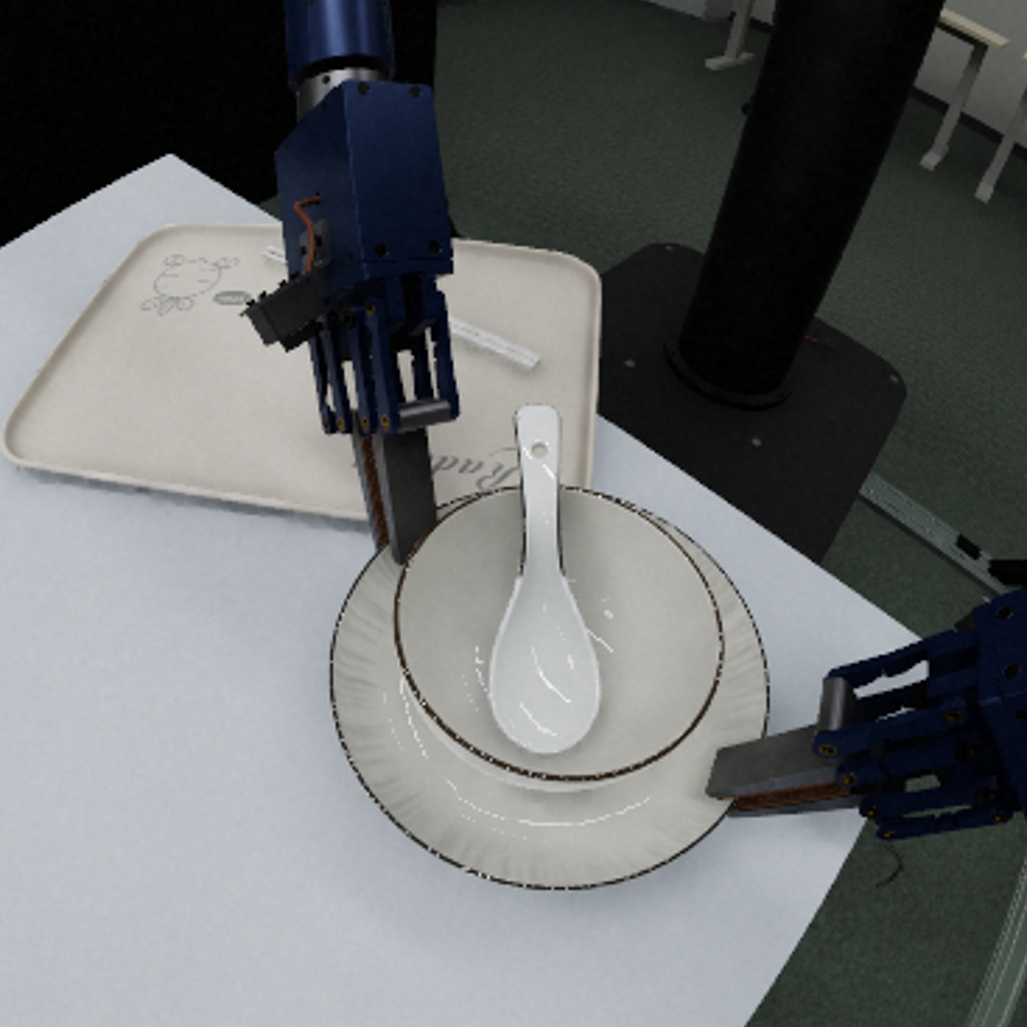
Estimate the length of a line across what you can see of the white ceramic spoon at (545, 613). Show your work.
True span ≈ 13.4 cm
Opposite edges: (545, 406), (545, 752)
Span in pixels = 752 − 406 = 346 px
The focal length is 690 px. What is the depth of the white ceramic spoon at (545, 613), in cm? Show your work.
Depth = focal length × true span ÷ span in pixels = 690 × 13.4 ÷ 346 = 26.7 cm
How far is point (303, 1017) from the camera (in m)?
0.21
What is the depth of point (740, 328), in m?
0.79
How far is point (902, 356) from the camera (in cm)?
163.6
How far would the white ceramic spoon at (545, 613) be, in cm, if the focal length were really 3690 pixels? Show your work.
Depth = focal length × true span ÷ span in pixels = 3690 × 13.4 ÷ 346 = 142.9 cm
